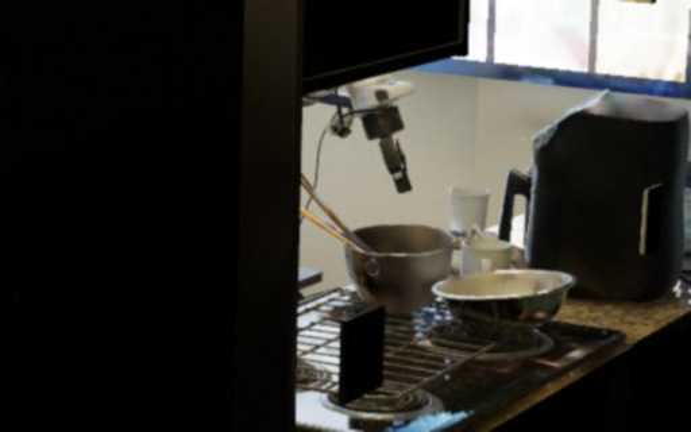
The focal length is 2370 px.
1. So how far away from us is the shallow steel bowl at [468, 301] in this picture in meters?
about 3.91 m
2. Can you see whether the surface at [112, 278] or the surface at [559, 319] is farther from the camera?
the surface at [559, 319]
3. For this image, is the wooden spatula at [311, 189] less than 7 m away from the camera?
yes
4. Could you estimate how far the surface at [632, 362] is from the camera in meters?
about 4.09 m
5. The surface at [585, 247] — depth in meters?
about 4.34 m
